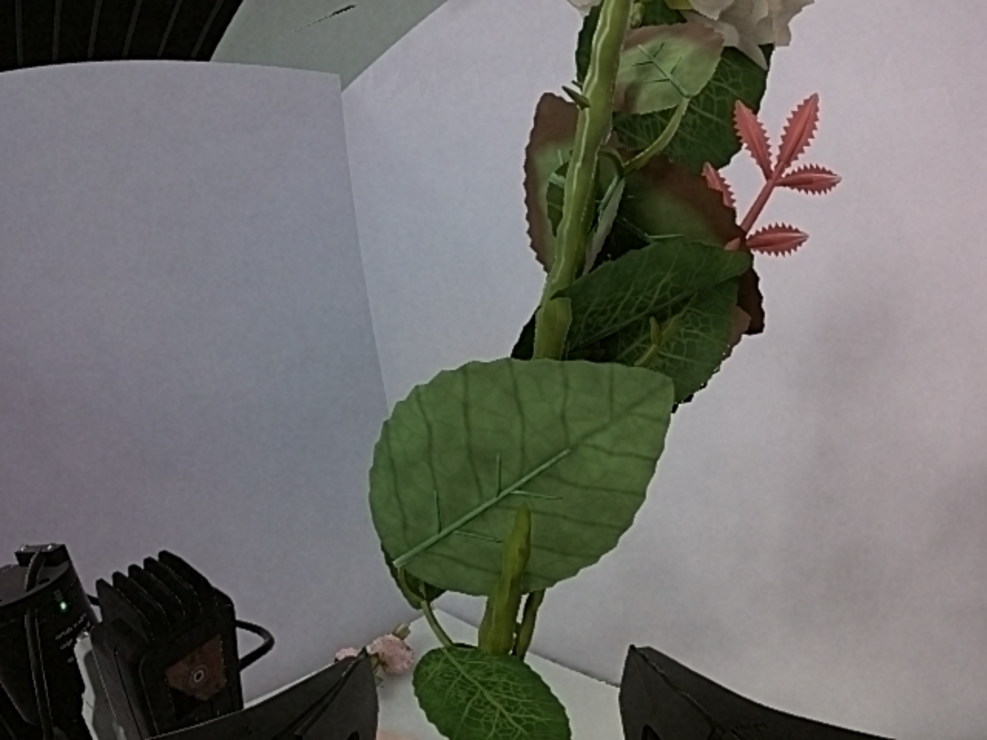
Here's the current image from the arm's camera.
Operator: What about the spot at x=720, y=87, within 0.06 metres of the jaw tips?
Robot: nope
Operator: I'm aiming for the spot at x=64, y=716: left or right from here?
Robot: left
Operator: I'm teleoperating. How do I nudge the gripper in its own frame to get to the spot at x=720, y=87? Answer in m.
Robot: right 0.050 metres, up 0.118 metres and forward 0.026 metres
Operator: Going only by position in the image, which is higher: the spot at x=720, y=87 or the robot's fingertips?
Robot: the spot at x=720, y=87
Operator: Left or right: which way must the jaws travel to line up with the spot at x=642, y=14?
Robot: right
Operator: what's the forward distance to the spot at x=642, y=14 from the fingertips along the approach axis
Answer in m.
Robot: roughly 0.019 metres
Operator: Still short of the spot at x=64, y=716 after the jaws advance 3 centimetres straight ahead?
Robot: nope
